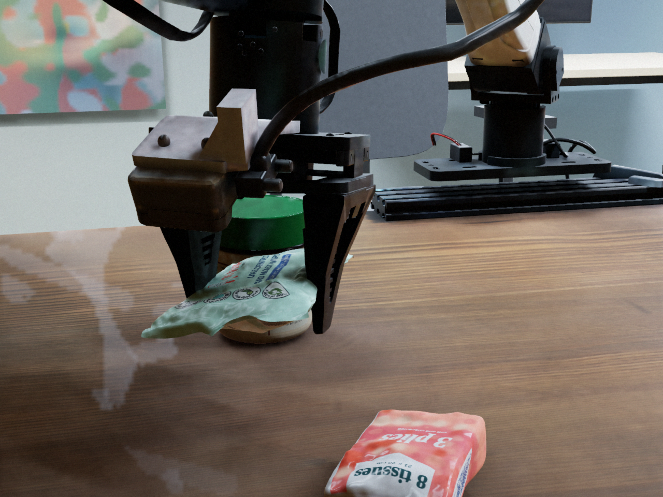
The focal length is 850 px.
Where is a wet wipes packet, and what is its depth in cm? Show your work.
Position in the image: (279, 277)
Opposite edges: (142, 333), (307, 278)
Apparent size = √((307 - 142)² + (333 - 278)²) = 174 px
Physical size ≈ 8.4 cm
Depth = focal length · physical size / apparent size = 850 · 8.4 / 174 = 41.0 cm
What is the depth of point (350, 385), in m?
0.497
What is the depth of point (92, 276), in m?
0.693
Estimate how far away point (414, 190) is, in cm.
90.1
